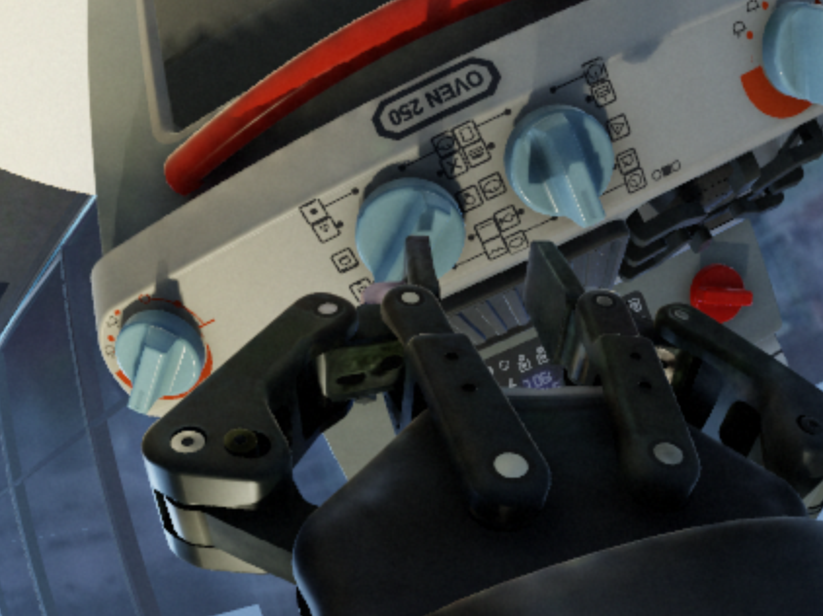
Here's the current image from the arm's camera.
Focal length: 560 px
The axial distance from the jaws to the point at x=147, y=203 is 10.3 centimetres.
The axial distance from the jaws to the point at x=619, y=61 is 3.9 centimetres.
Aligning the claw with the point at x=619, y=61 in the gripper frame takes 5.6 centimetres to the right and 6.3 centimetres up.
In the left-right direction, the point at x=147, y=203 is displaced from the claw by 14.7 centimetres to the left.
